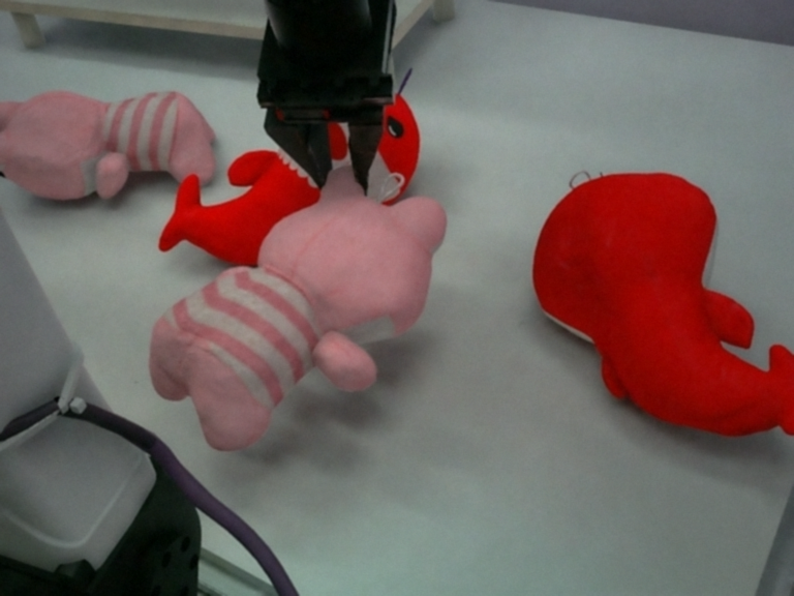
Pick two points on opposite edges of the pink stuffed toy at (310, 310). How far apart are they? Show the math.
Physical size ≈ 18.9 cm
Edge pixels: (195, 409), (439, 202)
Size in pixels = √((439 − 195)² + (409 − 202)²) = 320 px
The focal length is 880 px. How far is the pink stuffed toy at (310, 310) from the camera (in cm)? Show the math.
Depth = focal length × physical size / size in pixels = 880 × 18.9 / 320 = 52.0 cm
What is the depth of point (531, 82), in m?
0.86
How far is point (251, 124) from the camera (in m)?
0.86
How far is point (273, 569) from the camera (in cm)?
33.0
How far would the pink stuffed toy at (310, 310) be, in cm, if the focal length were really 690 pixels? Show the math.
Depth = focal length × physical size / size in pixels = 690 × 18.9 / 320 = 40.8 cm
